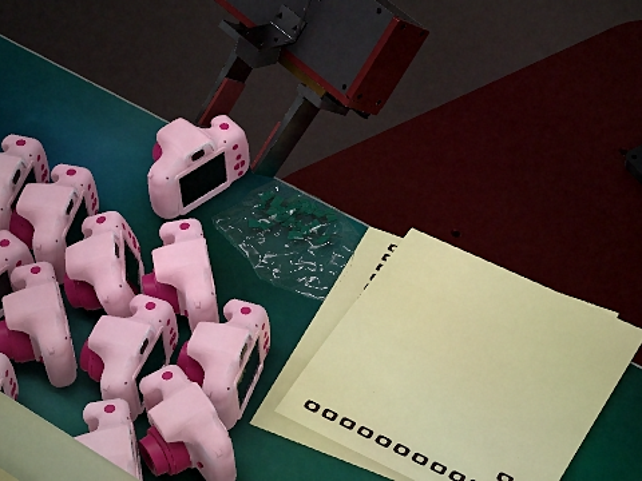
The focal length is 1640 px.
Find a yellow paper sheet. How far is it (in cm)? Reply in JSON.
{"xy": [454, 333], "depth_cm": 116.0}
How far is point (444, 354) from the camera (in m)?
1.148
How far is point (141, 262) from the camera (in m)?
1.186
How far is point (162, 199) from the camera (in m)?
1.207
